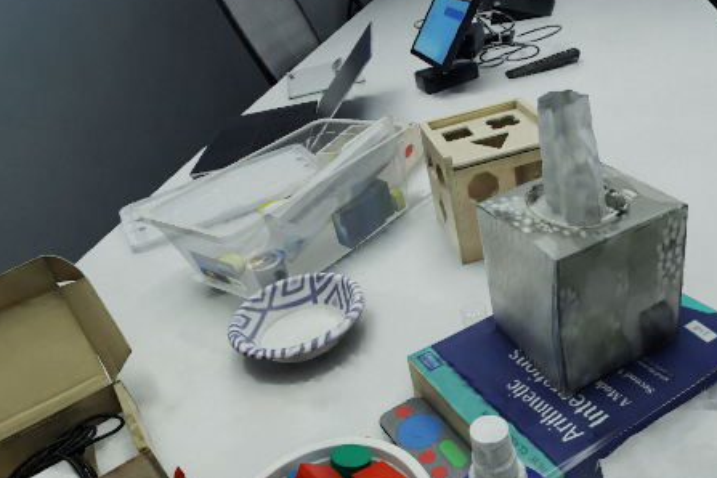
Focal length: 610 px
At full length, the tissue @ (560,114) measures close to 10 cm.
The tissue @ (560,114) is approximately 4 cm in width.
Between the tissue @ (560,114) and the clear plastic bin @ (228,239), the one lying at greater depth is the clear plastic bin.
